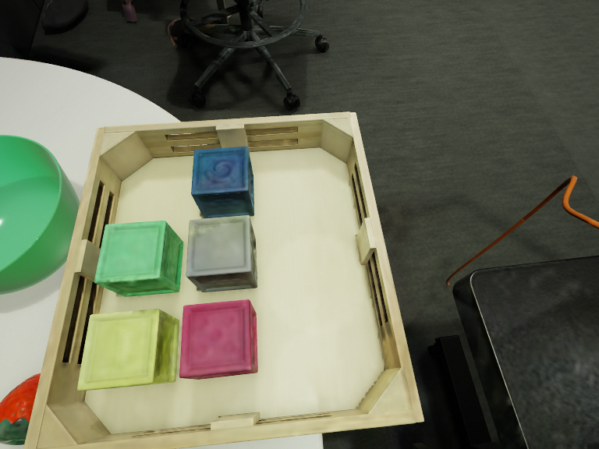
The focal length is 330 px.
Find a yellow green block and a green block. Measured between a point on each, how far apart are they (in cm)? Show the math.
Yellow green block: at (151, 331), depth ≈ 25.6 cm
Green block: at (143, 246), depth ≈ 28.9 cm
Difference across the image ≈ 6.8 cm
Depth difference = 28.9 − 25.6 = 3.3 cm
Total distance = √(difference across the image² + depth difference²) = √(6.8² + 3.3²) = 7.6 cm
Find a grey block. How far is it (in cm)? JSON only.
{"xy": [216, 251], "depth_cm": 28.7}
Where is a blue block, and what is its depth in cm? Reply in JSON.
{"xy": [225, 171], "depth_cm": 32.5}
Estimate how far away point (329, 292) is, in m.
0.325
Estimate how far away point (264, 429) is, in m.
0.233
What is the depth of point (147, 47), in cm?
162.5
